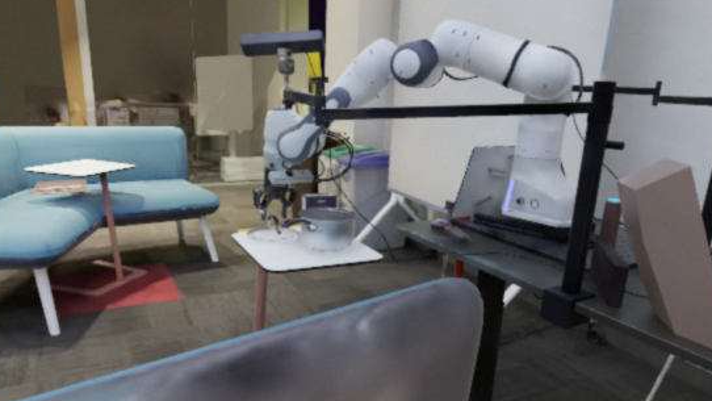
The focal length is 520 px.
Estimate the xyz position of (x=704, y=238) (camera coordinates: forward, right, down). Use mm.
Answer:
(742, 506, 56)

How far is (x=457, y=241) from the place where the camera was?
1.23m

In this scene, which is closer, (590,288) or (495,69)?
(590,288)

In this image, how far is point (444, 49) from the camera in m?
1.31

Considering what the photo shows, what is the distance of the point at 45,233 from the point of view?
2223mm

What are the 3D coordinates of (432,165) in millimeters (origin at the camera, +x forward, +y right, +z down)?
(2977, 440, -194)

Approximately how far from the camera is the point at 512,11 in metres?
2.37

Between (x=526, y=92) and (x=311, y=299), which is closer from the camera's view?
(x=526, y=92)

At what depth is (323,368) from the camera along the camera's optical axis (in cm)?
66.8

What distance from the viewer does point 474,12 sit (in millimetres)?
2609

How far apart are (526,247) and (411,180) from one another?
6.637ft

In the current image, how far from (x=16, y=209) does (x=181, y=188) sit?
2.934 feet

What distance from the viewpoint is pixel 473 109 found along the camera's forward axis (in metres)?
0.87

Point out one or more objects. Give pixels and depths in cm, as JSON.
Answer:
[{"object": "saucepan", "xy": [315, 228], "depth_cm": 152.4}]

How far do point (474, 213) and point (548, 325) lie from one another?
1.49 meters

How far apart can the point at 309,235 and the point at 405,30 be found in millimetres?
2033

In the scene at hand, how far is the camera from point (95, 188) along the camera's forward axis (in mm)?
3086

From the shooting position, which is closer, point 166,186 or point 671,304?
point 671,304
